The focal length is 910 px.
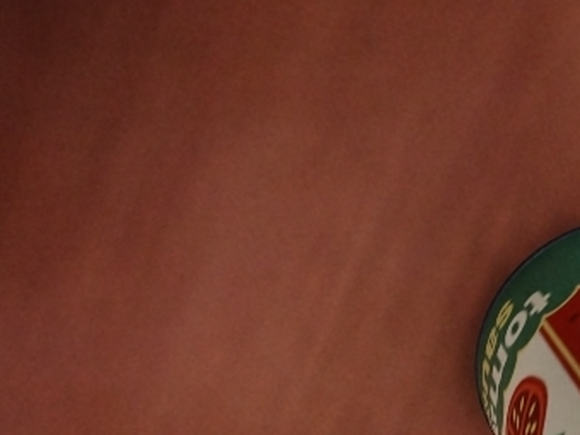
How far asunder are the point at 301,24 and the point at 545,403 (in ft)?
0.30

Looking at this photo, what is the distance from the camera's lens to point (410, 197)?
0.20 m

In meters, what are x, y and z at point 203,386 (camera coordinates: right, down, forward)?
(-0.020, 0.039, 0.211)

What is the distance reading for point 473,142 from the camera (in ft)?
0.64

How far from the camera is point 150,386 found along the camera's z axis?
0.21 metres

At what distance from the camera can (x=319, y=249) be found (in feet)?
0.67

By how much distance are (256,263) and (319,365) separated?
28 millimetres

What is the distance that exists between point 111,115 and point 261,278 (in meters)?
0.05

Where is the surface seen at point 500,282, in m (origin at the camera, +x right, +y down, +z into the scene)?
(0.047, 0.015, 0.203)

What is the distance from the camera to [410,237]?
20.2cm

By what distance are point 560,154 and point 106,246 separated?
0.333 feet

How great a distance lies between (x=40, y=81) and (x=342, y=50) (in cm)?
6.4

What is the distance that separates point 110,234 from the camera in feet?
0.67

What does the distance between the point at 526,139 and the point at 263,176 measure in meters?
0.06

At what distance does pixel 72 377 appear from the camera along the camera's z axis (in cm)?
21.1

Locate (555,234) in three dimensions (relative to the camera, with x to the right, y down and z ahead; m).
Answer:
(0.059, 0.004, 0.200)

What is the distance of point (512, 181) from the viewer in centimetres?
19.8

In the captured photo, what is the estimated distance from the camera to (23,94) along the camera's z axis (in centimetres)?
19.7
